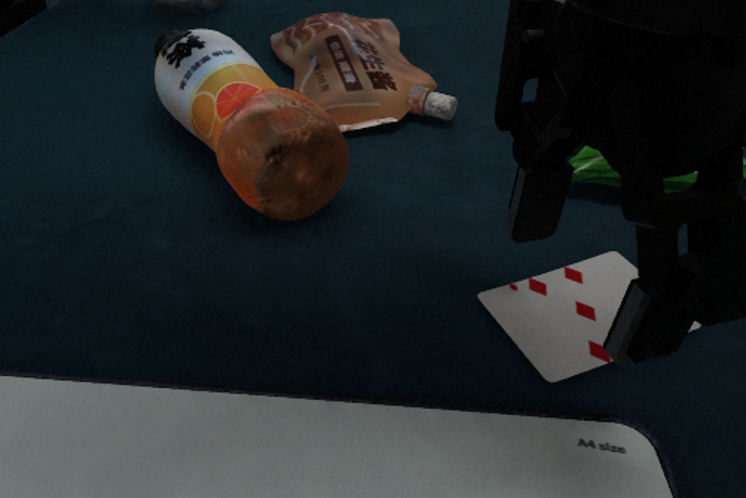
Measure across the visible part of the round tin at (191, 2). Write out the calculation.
Physical size ≈ 7.2 cm
Opposite edges: (153, 6), (224, 0)
Size in the image = sqrt((224 - 153)^2 + (6 - 0)^2) = 71 px
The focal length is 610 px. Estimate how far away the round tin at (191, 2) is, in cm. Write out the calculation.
Distance from the camera = focal length * physical size / size in the image = 610 * 7.2 / 71 = 61.9 cm
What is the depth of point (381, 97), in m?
0.436
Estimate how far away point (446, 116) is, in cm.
42.3
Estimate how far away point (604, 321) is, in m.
0.282
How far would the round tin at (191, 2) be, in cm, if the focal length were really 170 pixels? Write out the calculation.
Distance from the camera = focal length * physical size / size in the image = 170 * 7.2 / 71 = 17.2 cm
